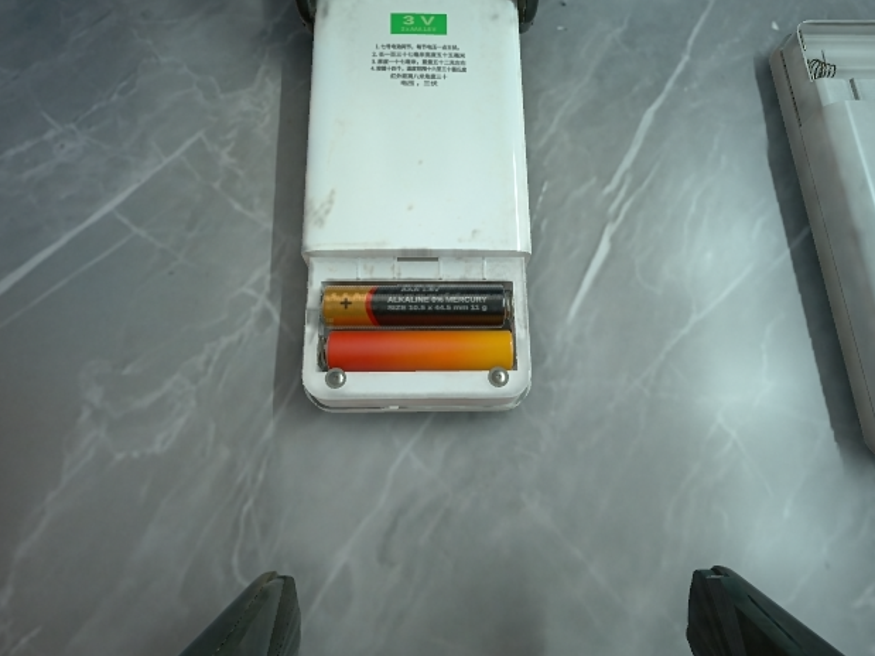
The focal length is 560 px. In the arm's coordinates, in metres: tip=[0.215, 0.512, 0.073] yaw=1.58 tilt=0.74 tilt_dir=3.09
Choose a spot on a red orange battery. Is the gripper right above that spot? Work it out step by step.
Red orange battery: at (486, 356)
Spot straight below the gripper: (475, 586)
Offset right in the image ≈ 0.001 m
Offset up in the image ≈ 0.050 m
Image right, in the arm's axes = (cos(yaw), sin(yaw)) = (cos(1.58), sin(1.58)) = (-0.009, 1.000)
Image up, in the arm's axes = (-sin(yaw), cos(yaw)) = (-1.000, -0.009)
Move = offset right × image right + offset up × image up = 0.001 × (-0.009, 1.000) + 0.050 × (-1.000, -0.009) = (-0.050, 0.001) m
Goal = tip + move = (0.215, 0.512) + (-0.050, 0.001) = (0.165, 0.513) m
Distance to move = √((-0.050)² + 0.001²) = 0.050 m
Lined up (within 0.02 m)? 0.050 ≥ 0.02, so no
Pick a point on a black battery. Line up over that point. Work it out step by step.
Black battery: at (461, 307)
Spot straight below the gripper: (475, 586)
Offset right in the image ≈ -0.004 m
Offset up in the image ≈ 0.062 m
Image right, in the arm's axes = (cos(yaw), sin(yaw)) = (cos(1.58), sin(1.58)) = (-0.009, 1.000)
Image up, in the arm's axes = (-sin(yaw), cos(yaw)) = (-1.000, -0.009)
Move = offset right × image right + offset up × image up = -0.004 × (-0.009, 1.000) + 0.062 × (-1.000, -0.009) = (-0.062, -0.005) m
Goal = tip + move = (0.215, 0.512) + (-0.062, -0.005) = (0.153, 0.507) m
Distance to move = √((-0.062)² + (-0.005)²) = 0.062 m
Already lined up (within 0.02 m)? 0.062 ≥ 0.02, so no
